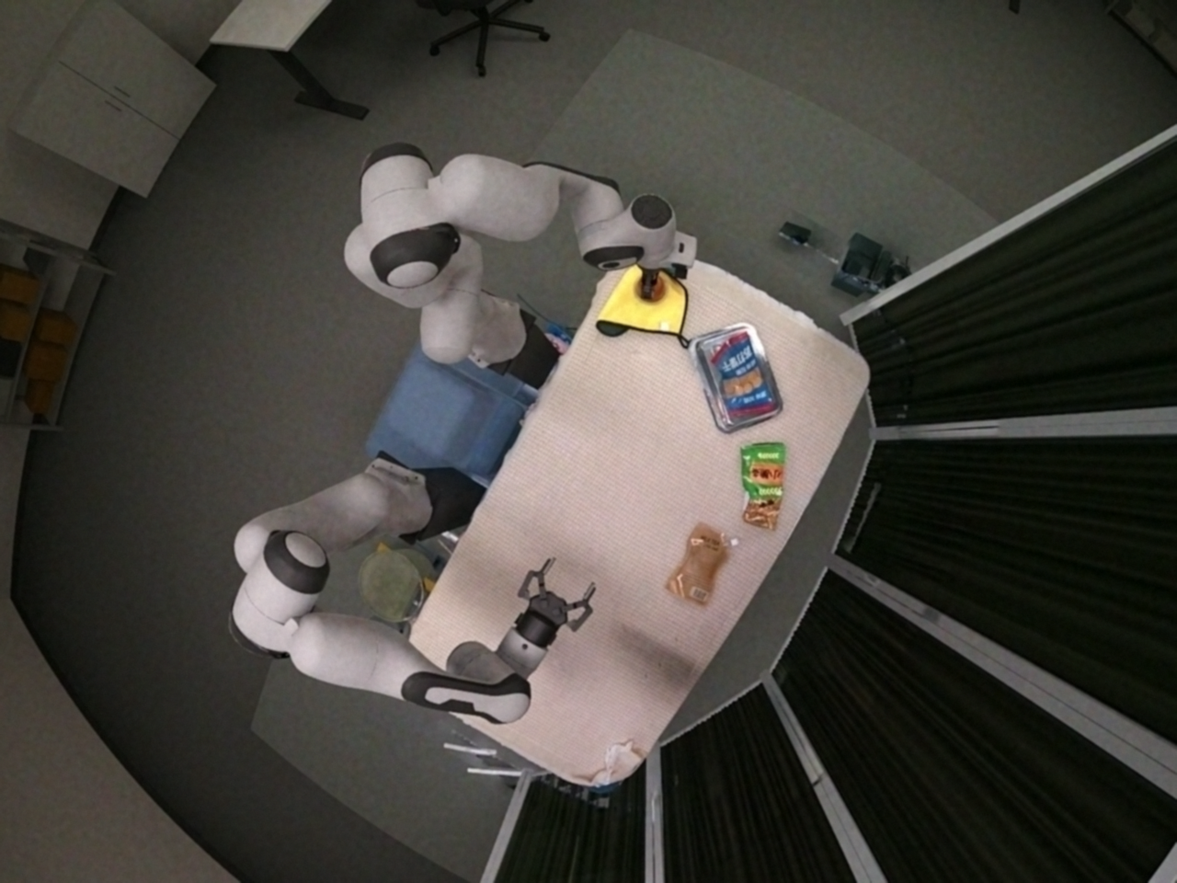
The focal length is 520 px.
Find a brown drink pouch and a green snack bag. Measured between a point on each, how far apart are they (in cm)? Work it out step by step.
Brown drink pouch: pixel (695, 579), depth ≈ 121.0 cm
Green snack bag: pixel (758, 505), depth ≈ 120.2 cm
Offset across the image ≈ 23.2 cm
Depth offset = 121.0 − 120.2 = 0.8 cm
Total distance = √(offset across the image² + depth offset²) = √(23.2² + 0.8²) = 23.2 cm
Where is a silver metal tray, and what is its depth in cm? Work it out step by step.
Location: (707, 342)
Edges: (718, 330), (754, 425)
Apparent size = √((754 − 718)² + (425 − 330)²) = 102 px
Actual size ≈ 24.6 cm
Depth = focal length × actual size ÷ apparent size = 520 × 24.6 ÷ 102 = 125.4 cm
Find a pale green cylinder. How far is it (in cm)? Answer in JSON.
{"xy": [405, 573], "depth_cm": 187.7}
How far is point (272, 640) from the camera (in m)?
0.624
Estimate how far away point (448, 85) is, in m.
2.144
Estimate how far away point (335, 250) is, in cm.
217.2
